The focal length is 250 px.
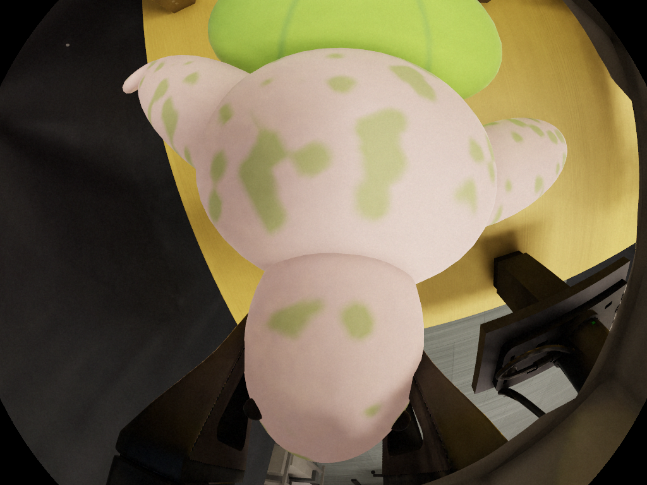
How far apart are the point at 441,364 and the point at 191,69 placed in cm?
172.2

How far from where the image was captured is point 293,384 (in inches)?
2.13

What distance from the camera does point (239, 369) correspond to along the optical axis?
0.218 feet

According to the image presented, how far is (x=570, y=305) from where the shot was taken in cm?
14.4

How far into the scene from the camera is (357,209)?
6.0 cm

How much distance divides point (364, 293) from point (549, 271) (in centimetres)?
30.2

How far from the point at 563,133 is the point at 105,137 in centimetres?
117.9

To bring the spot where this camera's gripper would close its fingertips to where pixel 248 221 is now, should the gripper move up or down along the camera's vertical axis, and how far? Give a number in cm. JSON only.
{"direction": "up", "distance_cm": 3.8}

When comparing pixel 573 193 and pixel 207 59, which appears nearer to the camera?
pixel 207 59

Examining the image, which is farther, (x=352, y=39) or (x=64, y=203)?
(x=64, y=203)

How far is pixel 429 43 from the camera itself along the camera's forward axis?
6.7cm

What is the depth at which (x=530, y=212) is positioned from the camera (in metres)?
0.257

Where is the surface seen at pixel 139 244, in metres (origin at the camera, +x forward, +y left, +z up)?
(0.764, 0.699, -0.006)

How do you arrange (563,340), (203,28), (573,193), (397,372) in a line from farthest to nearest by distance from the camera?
(573,193) > (203,28) > (563,340) > (397,372)

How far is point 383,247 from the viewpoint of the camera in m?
0.065

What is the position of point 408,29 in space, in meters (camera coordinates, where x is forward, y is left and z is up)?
(0.063, -0.031, 0.078)

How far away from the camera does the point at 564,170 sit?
22.6cm

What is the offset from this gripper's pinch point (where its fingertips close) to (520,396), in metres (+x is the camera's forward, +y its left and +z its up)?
(0.041, -0.180, -0.109)

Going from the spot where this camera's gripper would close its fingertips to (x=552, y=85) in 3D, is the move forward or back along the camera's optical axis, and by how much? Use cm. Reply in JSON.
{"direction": "forward", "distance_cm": 8.4}

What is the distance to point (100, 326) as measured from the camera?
0.509 metres

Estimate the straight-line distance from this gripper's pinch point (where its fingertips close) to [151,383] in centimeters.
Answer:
94.0

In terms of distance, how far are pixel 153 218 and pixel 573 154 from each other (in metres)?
1.264

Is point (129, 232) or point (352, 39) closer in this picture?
point (352, 39)

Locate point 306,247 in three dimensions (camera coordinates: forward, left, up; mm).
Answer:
(67, 5, -1)

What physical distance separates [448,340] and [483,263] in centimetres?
122.3

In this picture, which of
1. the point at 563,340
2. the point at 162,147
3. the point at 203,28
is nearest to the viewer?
the point at 563,340

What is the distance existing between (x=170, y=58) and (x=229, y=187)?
10.4 centimetres
